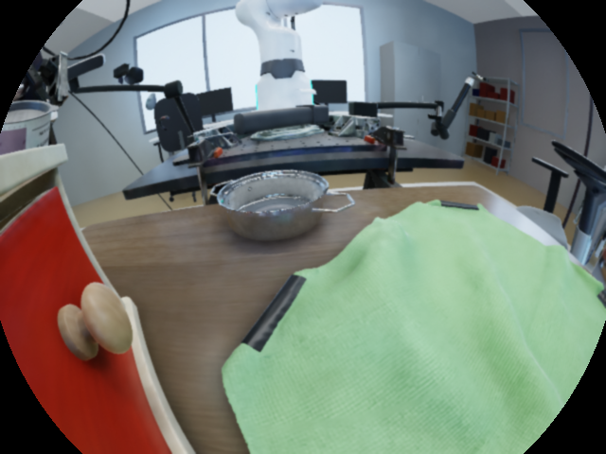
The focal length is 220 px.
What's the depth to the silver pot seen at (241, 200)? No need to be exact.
Around 22 centimetres
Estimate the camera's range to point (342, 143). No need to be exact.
Around 33 centimetres
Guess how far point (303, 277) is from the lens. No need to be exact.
Around 12 centimetres
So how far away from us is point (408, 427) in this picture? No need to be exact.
Around 5 centimetres
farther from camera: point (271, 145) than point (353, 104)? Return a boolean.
False
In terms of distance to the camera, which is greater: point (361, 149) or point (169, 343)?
Point (361, 149)
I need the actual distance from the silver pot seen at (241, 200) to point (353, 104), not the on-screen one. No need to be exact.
Around 38 centimetres
